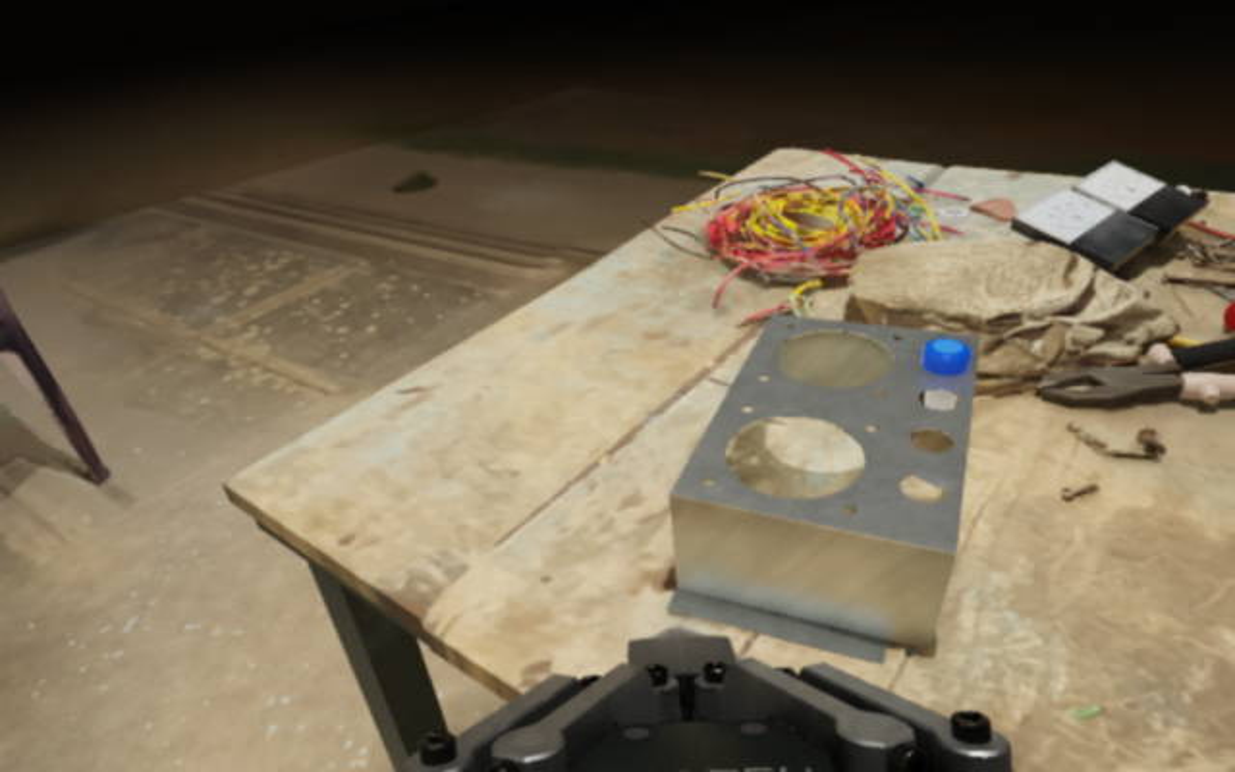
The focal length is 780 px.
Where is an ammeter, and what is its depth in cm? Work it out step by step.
Location: (1180, 209)
Edges: (1100, 167), (1182, 227)
Apparent span = sqrt((1182 - 1100)^2 + (227 - 167)^2) = 102 px
Actual span: about 9.6 cm
Depth = focal length * actual span / apparent span = 780 * 9.6 / 102 = 73.4 cm
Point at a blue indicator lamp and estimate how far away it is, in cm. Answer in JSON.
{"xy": [940, 358], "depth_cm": 45.6}
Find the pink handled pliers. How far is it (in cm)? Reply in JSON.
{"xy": [1125, 381], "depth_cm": 51.9}
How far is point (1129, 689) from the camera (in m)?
0.343
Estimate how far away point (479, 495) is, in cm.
50.4
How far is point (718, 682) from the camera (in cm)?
15.4
